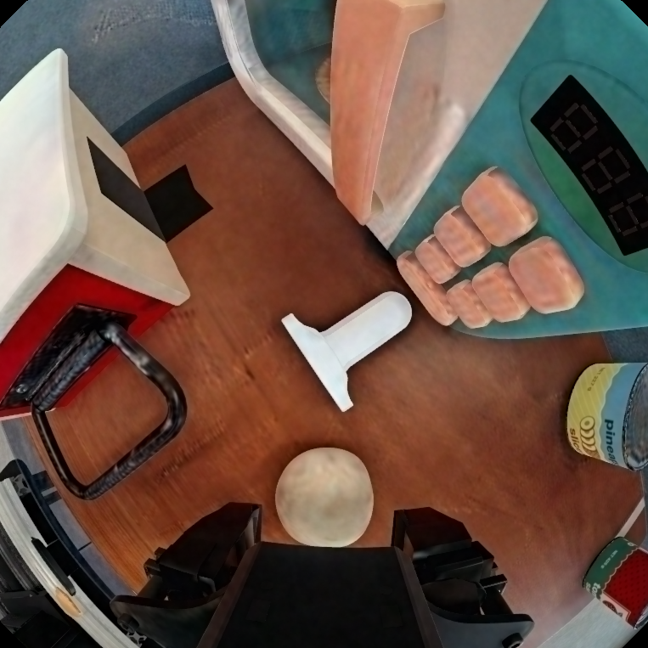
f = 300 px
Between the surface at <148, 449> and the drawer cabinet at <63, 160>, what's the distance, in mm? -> about 110 millimeters
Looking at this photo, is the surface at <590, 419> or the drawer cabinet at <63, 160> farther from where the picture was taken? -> the surface at <590, 419>
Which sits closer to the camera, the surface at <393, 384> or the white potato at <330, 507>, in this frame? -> the white potato at <330, 507>
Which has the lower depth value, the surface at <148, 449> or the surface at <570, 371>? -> the surface at <148, 449>
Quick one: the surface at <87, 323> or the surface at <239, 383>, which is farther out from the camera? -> the surface at <239, 383>
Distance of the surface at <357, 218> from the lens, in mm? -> about 119 millimeters
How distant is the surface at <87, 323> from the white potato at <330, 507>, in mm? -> about 125 millimeters
